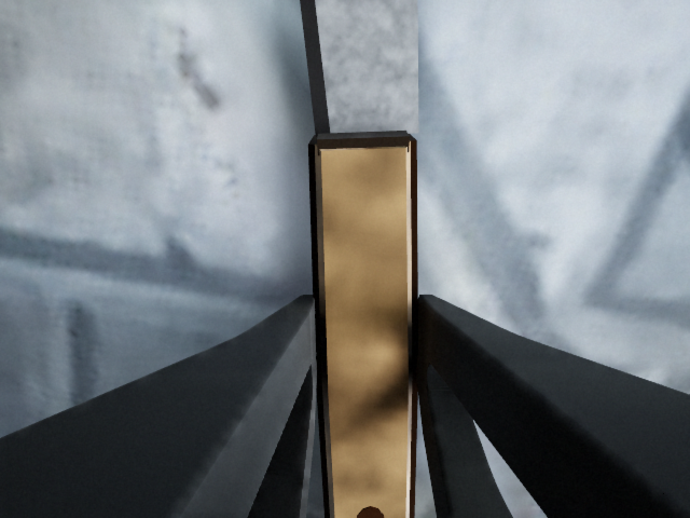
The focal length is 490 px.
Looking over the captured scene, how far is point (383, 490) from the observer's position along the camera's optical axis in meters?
0.105

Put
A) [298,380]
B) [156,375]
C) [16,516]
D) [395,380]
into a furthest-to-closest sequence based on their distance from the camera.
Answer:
[395,380]
[298,380]
[156,375]
[16,516]

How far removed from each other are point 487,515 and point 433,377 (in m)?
0.022

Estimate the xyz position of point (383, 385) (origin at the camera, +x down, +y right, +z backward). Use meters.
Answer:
(0.024, 0.007, -0.092)

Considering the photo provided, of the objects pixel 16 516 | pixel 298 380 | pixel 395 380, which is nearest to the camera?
pixel 16 516

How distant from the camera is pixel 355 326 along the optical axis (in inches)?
3.41

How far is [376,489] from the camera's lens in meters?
0.105

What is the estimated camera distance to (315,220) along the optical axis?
0.083 metres

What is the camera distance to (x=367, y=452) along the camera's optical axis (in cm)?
10.0

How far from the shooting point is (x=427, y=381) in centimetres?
8.5

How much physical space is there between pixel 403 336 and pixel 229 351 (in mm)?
41

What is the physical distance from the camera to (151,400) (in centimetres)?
4.0

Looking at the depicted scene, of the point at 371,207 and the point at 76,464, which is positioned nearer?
the point at 76,464

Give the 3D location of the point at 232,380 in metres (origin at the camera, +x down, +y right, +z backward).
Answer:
(0.011, -0.010, -0.045)

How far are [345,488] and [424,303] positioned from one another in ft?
0.153

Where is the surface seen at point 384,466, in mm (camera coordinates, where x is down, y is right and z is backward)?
(43, 8, -102)

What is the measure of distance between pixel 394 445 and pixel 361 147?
6.0cm

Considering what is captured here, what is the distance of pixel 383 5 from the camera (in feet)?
0.228

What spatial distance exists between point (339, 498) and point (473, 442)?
42 millimetres

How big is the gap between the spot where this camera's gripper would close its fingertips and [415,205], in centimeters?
2.8

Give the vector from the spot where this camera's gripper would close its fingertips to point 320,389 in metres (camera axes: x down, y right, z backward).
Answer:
(0.013, -0.009, -0.001)

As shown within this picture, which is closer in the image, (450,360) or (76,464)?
(76,464)

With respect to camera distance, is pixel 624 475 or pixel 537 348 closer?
pixel 624 475

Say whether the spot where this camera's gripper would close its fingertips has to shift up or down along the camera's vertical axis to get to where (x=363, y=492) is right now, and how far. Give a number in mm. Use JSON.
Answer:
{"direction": "down", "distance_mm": 37}

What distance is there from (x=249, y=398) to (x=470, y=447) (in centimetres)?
5.0

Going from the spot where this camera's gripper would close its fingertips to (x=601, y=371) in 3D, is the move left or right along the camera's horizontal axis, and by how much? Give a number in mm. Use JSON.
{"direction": "right", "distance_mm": 20}

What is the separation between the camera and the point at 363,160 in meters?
0.074
